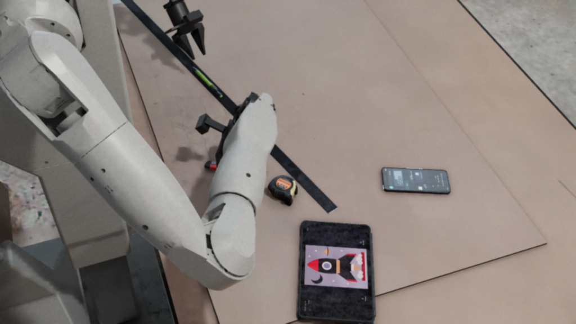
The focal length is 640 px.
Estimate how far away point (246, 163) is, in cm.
126.8
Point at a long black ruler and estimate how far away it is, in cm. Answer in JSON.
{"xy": [176, 50], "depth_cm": 195.0}
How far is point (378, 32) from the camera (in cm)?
206.7
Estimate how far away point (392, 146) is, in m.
1.75
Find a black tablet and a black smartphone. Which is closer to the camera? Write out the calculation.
Black tablet: at (324, 256), depth ≈ 148.8 cm
Black smartphone: at (421, 183), depth ≈ 165.5 cm
Compare the depths: 148.8 < 165.5
Closer to the camera: black tablet
